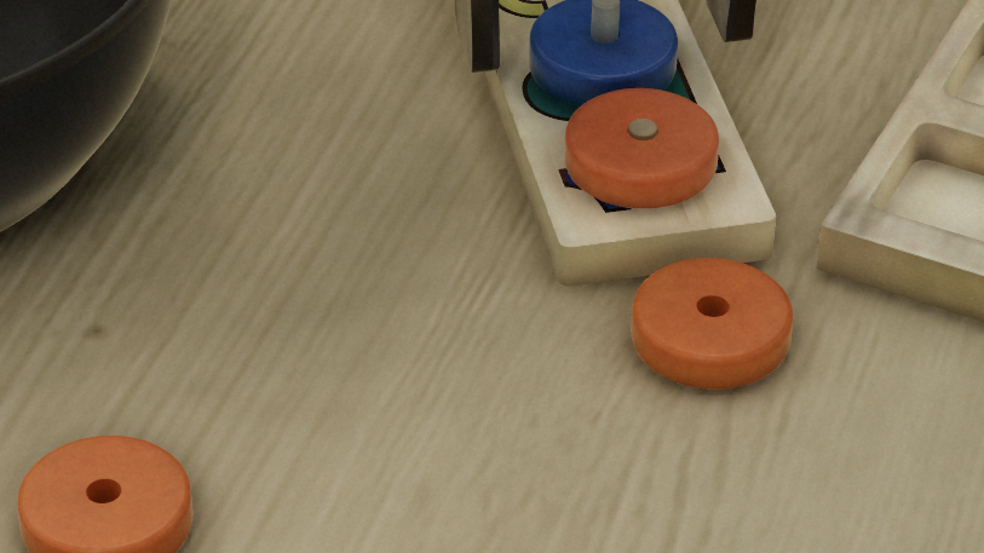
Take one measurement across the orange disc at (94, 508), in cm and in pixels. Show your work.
True span ≈ 3.7 cm
Edge pixels: (16, 508), (192, 508)
Span in the image = 192 − 16 = 176 px
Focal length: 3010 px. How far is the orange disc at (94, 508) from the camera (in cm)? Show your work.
Depth = focal length × true span ÷ span in the image = 3010 × 3.7 ÷ 176 = 63.3 cm
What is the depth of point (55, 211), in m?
0.739
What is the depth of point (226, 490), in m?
0.665
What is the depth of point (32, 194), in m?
0.709
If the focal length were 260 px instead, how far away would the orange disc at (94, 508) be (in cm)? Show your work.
Depth = focal length × true span ÷ span in the image = 260 × 3.7 ÷ 176 = 5.5 cm
